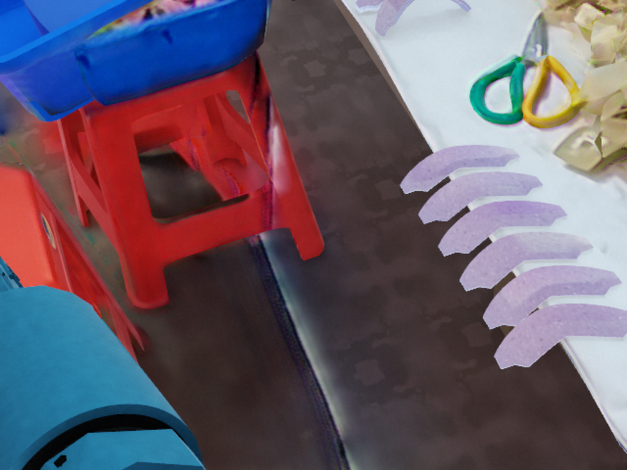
<question>What's the camera depth reading for the green yellow scissors near (524, 114) (mm)?</question>
<answer>847 millimetres</answer>
<question>Which one is less deep in the scene, the red plastic stool near (97, 149) or the spot at (30, 100)?</question>
<answer>The spot at (30, 100)</answer>
<question>How far does the camera sit from the spot at (598, 27) (mm)?</question>
<answer>875 millimetres</answer>
<question>The spot at (0, 20) or the spot at (625, 141), farther from camera?</question>
<answer>The spot at (0, 20)</answer>
